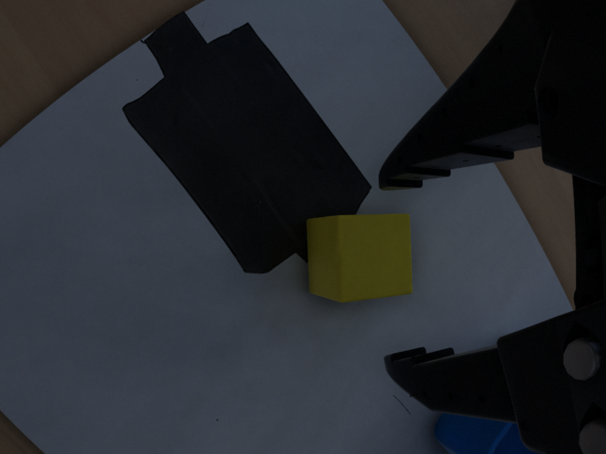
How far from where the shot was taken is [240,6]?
0.456ft

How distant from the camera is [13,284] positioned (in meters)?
0.112

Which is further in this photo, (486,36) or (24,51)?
(486,36)

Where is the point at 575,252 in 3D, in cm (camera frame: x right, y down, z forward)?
(14.7, 1.4, 20.6)

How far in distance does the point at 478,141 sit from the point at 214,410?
0.113 meters

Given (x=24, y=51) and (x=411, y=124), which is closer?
(x=24, y=51)

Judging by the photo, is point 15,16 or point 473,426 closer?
point 15,16

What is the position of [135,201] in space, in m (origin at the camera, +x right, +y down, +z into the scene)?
(-0.051, -0.008, 0.127)

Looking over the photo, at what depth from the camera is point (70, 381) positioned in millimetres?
117

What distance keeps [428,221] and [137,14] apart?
0.429 ft

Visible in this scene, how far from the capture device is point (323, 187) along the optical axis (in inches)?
5.82

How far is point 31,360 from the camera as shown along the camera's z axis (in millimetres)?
113

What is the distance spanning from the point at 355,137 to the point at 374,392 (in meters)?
0.093

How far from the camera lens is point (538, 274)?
0.609ft

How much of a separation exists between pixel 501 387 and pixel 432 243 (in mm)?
99

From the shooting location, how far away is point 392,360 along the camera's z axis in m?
0.107

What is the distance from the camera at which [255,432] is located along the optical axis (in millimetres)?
137

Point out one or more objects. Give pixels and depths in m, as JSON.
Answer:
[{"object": "yellow cube", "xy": [373, 268], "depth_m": 0.126}]
